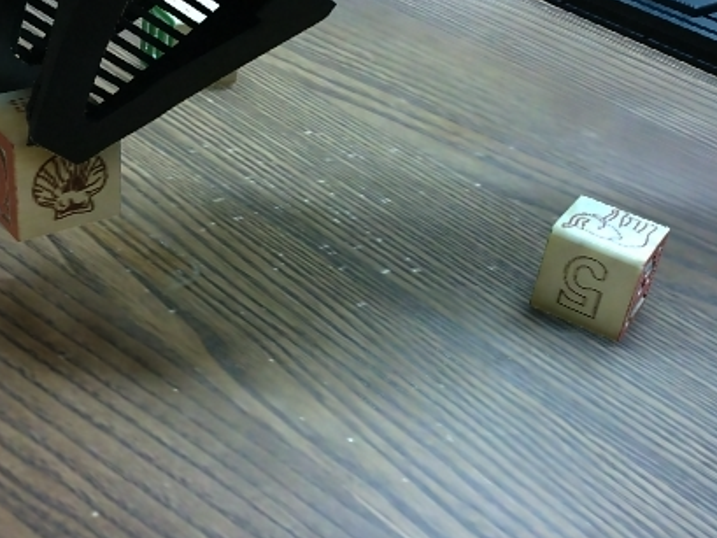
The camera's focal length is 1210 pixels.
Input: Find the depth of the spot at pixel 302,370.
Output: Roughly 0.339 m.
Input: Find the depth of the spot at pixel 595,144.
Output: Roughly 0.505 m.
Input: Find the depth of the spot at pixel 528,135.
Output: Roughly 0.501 m.
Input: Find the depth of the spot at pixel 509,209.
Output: Roughly 0.442 m.
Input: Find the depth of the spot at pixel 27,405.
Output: Roughly 0.307 m.
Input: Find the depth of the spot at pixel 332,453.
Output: Roughly 0.311 m.
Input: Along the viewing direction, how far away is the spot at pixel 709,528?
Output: Roughly 0.311 m.
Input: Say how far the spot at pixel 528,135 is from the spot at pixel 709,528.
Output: Roughly 0.226 m.
